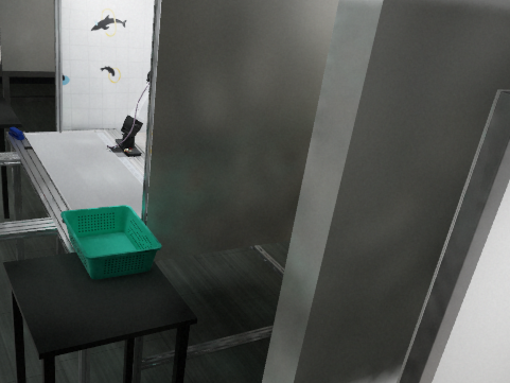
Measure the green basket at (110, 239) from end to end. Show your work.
Real span ≈ 27.0 cm
Endpoints: (73, 246), (152, 233)
Span in the image = √((152 − 73)² + (246 − 233)²) = 80 px
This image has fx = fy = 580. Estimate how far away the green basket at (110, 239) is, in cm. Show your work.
Depth = focal length × real span / span in the image = 580 × 27.0 / 80 = 195.8 cm
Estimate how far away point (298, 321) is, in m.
2.262
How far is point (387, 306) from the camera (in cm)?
244.6
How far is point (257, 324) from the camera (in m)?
3.103
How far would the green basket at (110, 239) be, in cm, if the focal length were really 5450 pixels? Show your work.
Depth = focal length × real span / span in the image = 5450 × 27.0 / 80 = 1839.4 cm
